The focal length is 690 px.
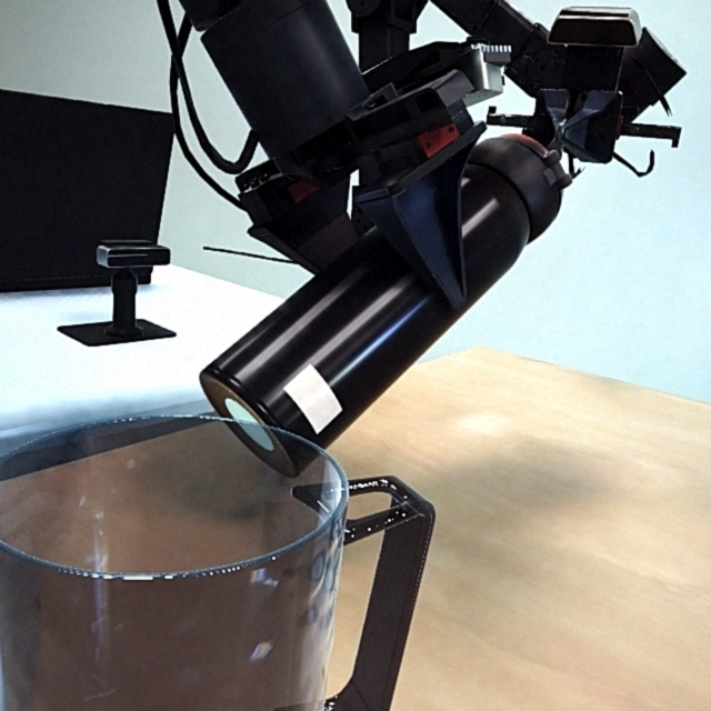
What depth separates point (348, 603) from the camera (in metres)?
0.28

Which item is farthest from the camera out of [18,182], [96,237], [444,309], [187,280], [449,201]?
[187,280]

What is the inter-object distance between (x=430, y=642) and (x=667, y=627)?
0.10m

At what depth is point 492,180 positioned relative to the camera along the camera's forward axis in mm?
353

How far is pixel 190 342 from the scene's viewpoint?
0.79 metres

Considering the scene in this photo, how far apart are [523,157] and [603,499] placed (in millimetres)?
194

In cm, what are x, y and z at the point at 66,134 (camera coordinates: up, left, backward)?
(28.7, 37.7, -90.0)

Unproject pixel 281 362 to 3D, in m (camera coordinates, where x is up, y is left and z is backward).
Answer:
(-0.003, 0.031, -0.293)

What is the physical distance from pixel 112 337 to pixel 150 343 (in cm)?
4.2

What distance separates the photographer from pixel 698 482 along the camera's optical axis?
0.42 meters

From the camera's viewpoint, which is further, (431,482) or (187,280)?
(187,280)

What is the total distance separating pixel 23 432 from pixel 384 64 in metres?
0.42

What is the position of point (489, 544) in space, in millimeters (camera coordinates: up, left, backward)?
(-91, -64, -331)

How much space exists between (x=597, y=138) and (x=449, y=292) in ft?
1.25

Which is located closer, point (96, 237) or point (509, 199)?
point (509, 199)

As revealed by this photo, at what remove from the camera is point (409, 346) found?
1.057 feet

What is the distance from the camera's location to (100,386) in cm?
62.9

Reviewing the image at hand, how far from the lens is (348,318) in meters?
0.31

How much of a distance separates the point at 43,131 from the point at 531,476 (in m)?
0.77

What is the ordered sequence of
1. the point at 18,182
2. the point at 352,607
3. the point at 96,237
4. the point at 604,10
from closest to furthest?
the point at 352,607
the point at 604,10
the point at 18,182
the point at 96,237

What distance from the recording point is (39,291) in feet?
3.20

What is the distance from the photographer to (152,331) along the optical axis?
2.658ft

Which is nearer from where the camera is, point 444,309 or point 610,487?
point 444,309
